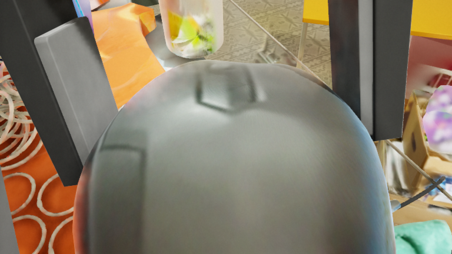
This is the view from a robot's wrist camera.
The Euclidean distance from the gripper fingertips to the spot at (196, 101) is 0.9 in.
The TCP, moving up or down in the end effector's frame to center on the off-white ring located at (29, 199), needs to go 3.5 in down.
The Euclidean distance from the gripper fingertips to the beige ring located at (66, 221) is 8.5 in.
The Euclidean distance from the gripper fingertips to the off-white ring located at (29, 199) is 9.5 in.
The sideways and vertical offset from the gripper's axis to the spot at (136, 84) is 3.2 in left and 1.1 in down.
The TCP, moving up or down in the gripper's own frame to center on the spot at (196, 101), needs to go 0.6 in up.
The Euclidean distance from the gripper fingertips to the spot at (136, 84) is 11.3 in.
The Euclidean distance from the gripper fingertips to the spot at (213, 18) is 14.8 in.
